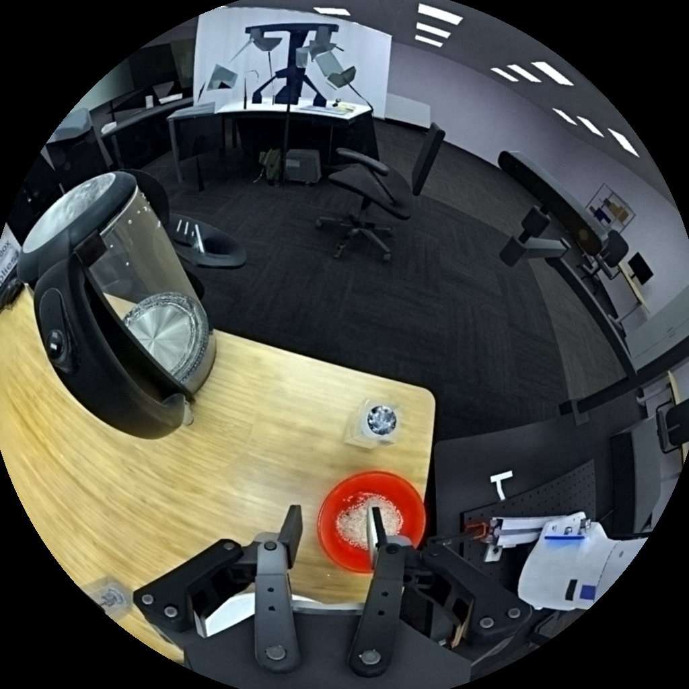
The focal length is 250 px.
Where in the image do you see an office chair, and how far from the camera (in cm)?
(379,177), 133.7 cm

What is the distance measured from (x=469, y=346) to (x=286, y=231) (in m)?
1.455

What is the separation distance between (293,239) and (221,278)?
0.562 metres

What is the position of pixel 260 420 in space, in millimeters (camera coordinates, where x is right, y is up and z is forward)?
(-99, -89, 272)

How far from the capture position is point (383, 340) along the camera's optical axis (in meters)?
1.312

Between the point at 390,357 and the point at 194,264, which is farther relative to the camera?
the point at 390,357

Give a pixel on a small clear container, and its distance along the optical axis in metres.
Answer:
(372,421), 0.214 metres

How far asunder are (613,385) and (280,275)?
155.3 cm

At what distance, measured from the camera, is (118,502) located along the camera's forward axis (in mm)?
171

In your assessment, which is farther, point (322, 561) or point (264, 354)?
point (264, 354)

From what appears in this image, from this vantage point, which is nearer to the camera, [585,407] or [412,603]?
[585,407]

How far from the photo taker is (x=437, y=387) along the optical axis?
1.236m

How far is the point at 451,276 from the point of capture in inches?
67.41

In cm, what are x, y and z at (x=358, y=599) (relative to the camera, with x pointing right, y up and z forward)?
(1.7, -30.0, 18.1)

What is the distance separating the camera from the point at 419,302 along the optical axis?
4.925 feet

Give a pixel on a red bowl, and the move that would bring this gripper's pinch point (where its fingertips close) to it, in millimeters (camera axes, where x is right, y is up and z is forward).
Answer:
(357,562), offset (19, -112, 55)

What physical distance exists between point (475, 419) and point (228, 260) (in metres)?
1.339

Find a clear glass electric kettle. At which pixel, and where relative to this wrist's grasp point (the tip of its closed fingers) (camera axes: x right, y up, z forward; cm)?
(109,352), offset (-12.6, 10.2, -3.1)

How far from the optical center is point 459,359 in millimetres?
1350

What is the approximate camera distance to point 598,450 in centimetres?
38.2

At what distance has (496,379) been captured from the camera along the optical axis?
133.6 centimetres
